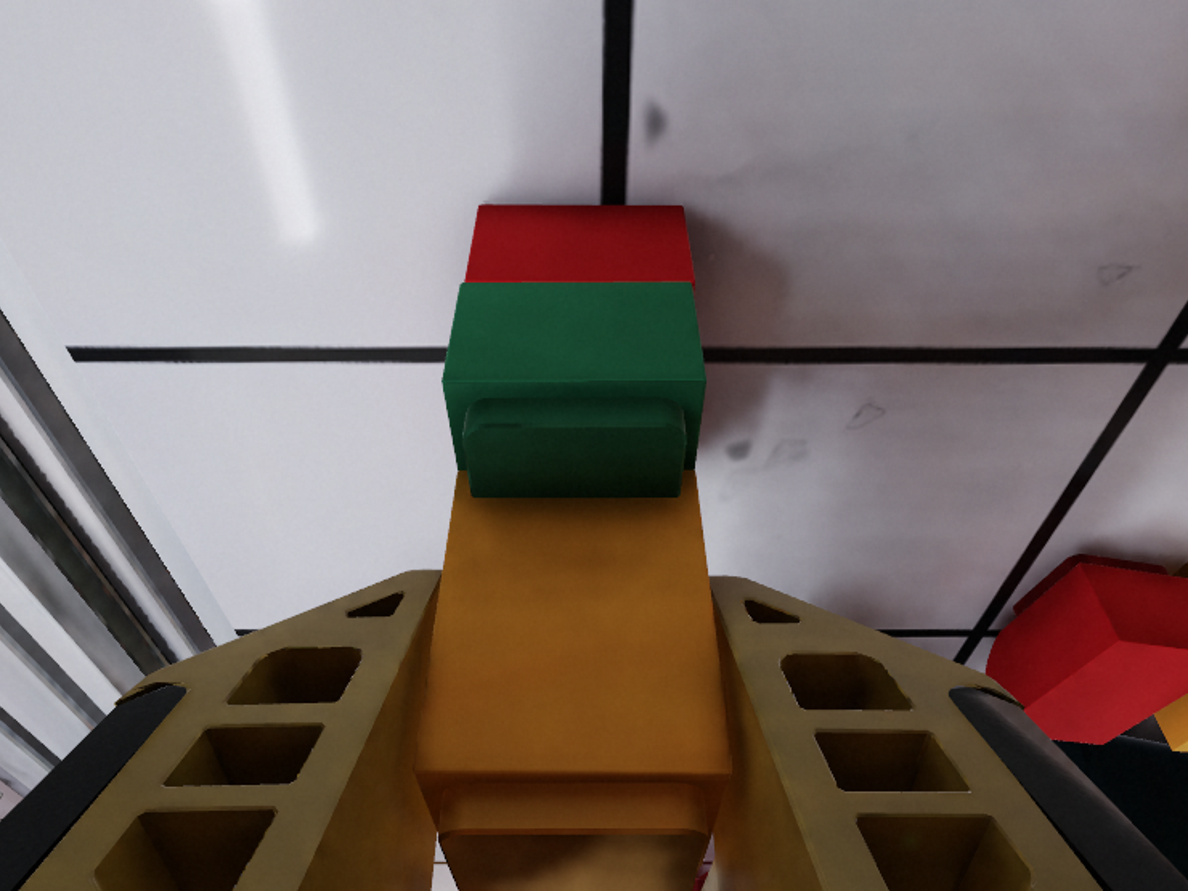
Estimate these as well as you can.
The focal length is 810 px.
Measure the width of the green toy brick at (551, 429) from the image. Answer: Approximately 31 mm.
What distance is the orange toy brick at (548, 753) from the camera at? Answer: That's 80 mm.
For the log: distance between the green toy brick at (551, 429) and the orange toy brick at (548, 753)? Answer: Around 34 mm.
